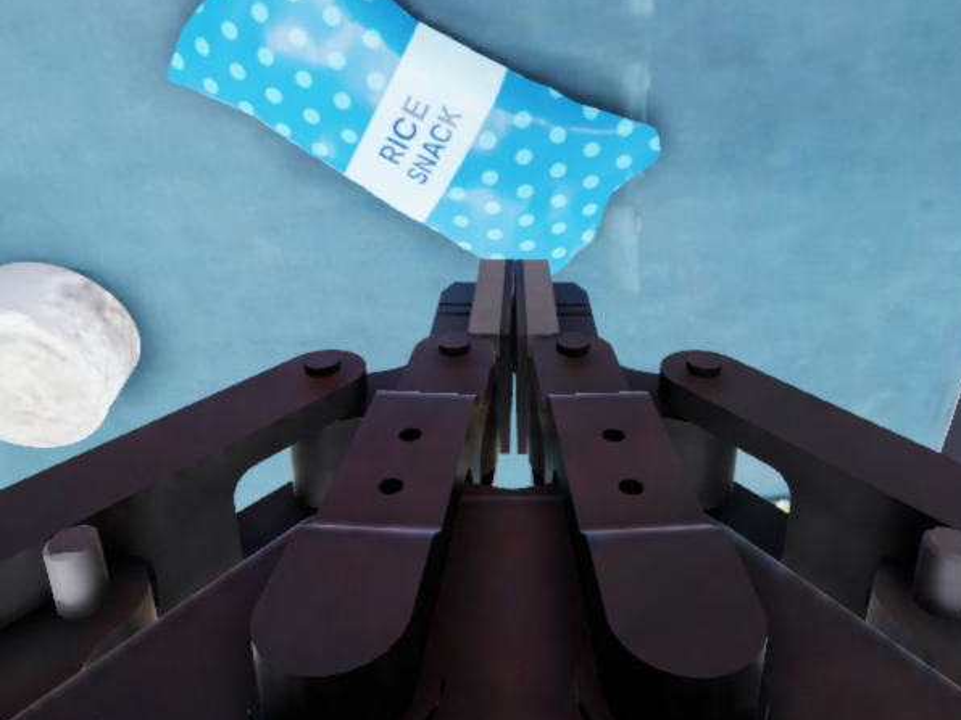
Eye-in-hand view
Alignment to the blue snack packet seen at (445, 100), two components please: lateral and vertical. (in mm) Answer: Adjust 18 mm to the left and 32 mm up.
How far above or below the gripper's pointing line is the silver round tin seen at (100, 339) in the wrist camera image? (in mm) Answer: 48 mm down.
how far do the fingers have to go forward to get to the blue snack packet seen at (445, 100)
(in mm) Answer: That'd be 67 mm.
To line the hand up with the surface at (274, 480), how far left or right, and how far up or down? (in mm) Answer: Move the gripper 97 mm to the left and 130 mm down.
my fingertips and the surface at (455, 179): how far apart? (in mm) Answer: Around 71 mm, I'd say.
Vertically, in the tool's frame, how far is it from the tool tip's line to the surface at (531, 144)? (in mm) Answer: Offset is 20 mm up.
how much do we shift the wrist sideways to center the fingers on the silver round tin seen at (100, 339)
(in mm) Answer: 134 mm to the left to line up with the silver round tin seen at (100, 339).
